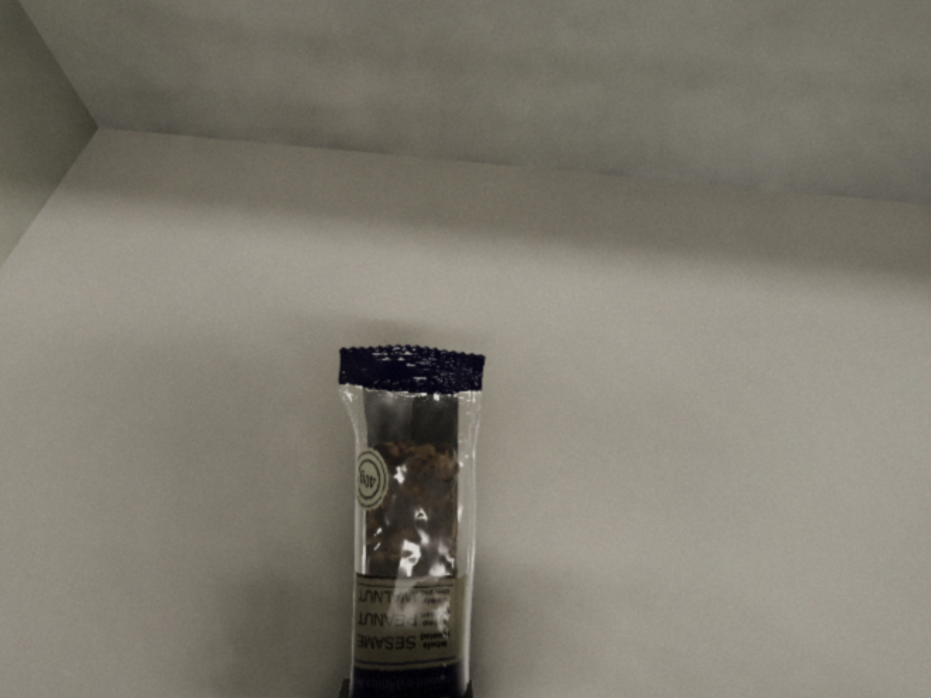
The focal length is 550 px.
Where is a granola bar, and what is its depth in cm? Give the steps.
Pixel: (403, 650)
Edge pixels: (354, 549), (474, 555)
Apparent size = √((474 − 354)² + (555 − 549)²) = 120 px
Real size ≈ 3.6 cm
Depth = focal length × real size / apparent size = 550 × 3.6 / 120 = 16.5 cm
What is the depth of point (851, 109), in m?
0.261
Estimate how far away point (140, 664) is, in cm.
18.7
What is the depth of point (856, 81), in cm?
24.9
